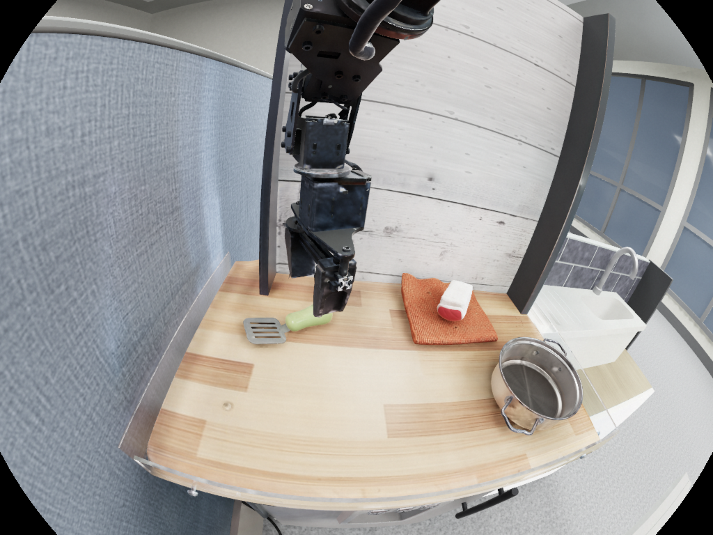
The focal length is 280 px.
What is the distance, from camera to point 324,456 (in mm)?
156

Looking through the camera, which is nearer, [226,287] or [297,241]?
[297,241]

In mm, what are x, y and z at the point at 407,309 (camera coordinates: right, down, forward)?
(55, 45, 290)

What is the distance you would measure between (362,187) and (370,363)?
0.148 meters

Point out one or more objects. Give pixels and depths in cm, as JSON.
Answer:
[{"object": "spatula", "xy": [297, 322], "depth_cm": 24.6}, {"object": "silver metal pot", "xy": [521, 391], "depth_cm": 21.5}]

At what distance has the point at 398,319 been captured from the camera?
29.1 centimetres

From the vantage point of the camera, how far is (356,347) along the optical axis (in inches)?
9.81

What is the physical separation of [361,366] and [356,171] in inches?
6.36

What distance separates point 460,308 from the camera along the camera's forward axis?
0.259m

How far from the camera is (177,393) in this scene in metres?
0.170

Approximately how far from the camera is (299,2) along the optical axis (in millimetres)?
76

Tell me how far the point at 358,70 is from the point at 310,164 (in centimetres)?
6.9

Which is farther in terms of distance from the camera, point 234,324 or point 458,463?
point 234,324

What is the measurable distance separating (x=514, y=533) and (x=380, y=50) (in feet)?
3.327

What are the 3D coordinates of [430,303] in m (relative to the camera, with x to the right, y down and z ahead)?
(0.084, 0.041, 0.305)

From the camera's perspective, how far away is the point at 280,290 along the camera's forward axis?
0.303 meters

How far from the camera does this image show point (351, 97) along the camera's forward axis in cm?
15.3

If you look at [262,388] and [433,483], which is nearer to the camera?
[433,483]
